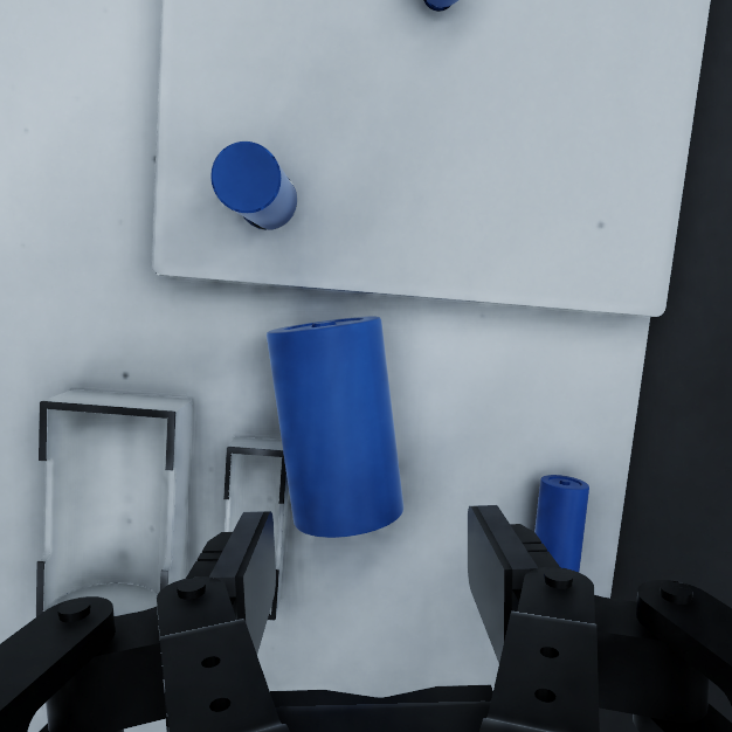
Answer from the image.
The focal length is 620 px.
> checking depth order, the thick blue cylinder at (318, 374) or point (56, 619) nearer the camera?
point (56, 619)
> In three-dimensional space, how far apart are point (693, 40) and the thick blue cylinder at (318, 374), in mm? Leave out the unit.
140
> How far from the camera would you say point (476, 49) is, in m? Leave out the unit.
0.173
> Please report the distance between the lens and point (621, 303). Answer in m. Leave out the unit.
0.183
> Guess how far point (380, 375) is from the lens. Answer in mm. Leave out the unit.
173
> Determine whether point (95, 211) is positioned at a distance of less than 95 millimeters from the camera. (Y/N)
N
